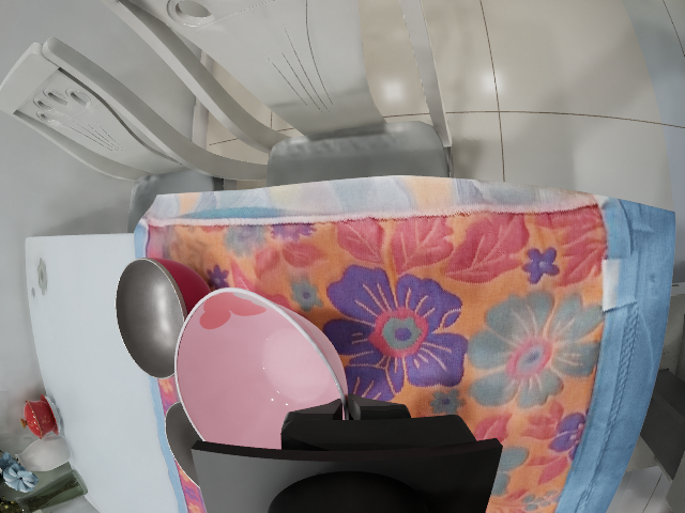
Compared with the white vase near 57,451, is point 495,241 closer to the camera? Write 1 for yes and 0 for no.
1
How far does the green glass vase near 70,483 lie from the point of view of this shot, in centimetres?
around 55.1 cm
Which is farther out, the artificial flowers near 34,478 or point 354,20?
the artificial flowers near 34,478
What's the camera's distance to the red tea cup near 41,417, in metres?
around 0.529 m
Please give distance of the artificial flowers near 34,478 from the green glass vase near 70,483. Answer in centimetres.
around 12.4 cm
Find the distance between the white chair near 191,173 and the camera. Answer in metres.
around 0.742 m
